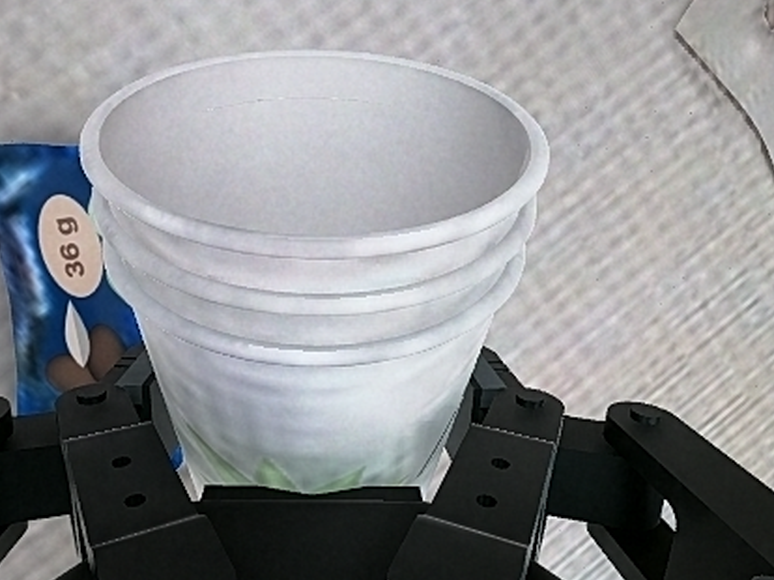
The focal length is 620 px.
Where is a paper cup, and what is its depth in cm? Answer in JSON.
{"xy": [453, 174], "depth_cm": 11.8}
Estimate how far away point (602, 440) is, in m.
0.11
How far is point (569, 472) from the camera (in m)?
0.11
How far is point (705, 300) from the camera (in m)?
0.28
